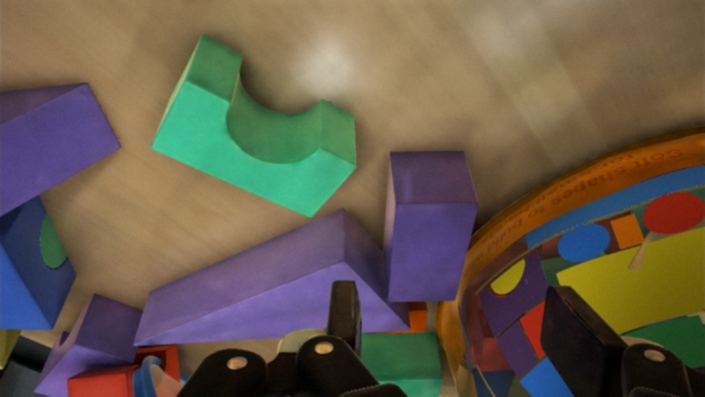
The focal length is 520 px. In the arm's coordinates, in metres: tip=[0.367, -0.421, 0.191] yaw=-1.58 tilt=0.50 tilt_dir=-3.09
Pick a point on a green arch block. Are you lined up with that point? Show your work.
Green arch block: pixel (209, 137)
Spot straight below the gripper: (412, 113)
Error right in the image ≈ -0.085 m
Error up in the image ≈ 0.014 m (as if seen from straight overhead; perspective puts the point's pixel below the landing spot)
Image right, in the arm's axes = (cos(yaw), sin(yaw)) = (cos(-1.58), sin(-1.58)) = (-0.009, -1.000)
Image up, in the arm's axes = (-sin(yaw), cos(yaw)) = (1.000, -0.009)
Move = error right × image right + error up × image up = -0.085 × (-0.009, -1.000) + 0.014 × (1.000, -0.009) = (0.015, 0.085) m
New position = tip + move = (0.367, -0.421) + (0.015, 0.085) = (0.382, -0.336) m
Distance to move = √(0.015² + 0.085²) = 0.086 m
Lined up (within 0.02 m)? 0.086 ≥ 0.02, so no
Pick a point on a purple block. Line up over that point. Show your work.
Purple block: pixel (432, 256)
Spot straight below the gripper: (412, 113)
Error right in the image ≈ 0.013 m
Error up in the image ≈ -0.059 m
Image right, in the arm's axes = (cos(yaw), sin(yaw)) = (cos(-1.58), sin(-1.58)) = (-0.009, -1.000)
Image up, in the arm's axes = (-sin(yaw), cos(yaw)) = (1.000, -0.009)
Move = error right × image right + error up × image up = 0.013 × (-0.009, -1.000) + (-0.059) × (1.000, -0.009) = (-0.059, -0.012) m
New position = tip + move = (0.367, -0.421) + (-0.059, -0.012) = (0.308, -0.433) m
Distance to move = √((-0.059)² + (-0.012)²) = 0.060 m
Lined up already (within 0.02 m)? 0.060 ≥ 0.02, so no
